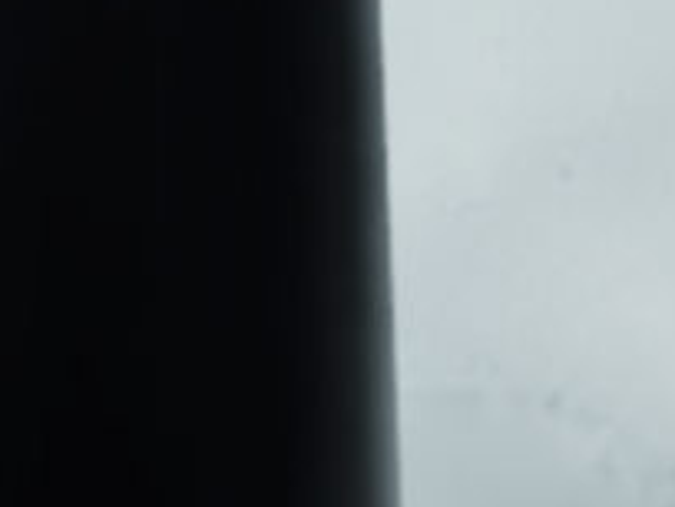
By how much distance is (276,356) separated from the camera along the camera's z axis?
81 millimetres

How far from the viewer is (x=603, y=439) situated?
1.734 feet

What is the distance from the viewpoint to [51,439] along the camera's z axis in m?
0.077

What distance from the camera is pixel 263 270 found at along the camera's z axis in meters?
0.081

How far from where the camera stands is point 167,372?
0.078 meters

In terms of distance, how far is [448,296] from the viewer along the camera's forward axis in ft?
1.964

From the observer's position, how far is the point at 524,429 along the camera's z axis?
0.563 m

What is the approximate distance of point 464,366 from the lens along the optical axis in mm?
591
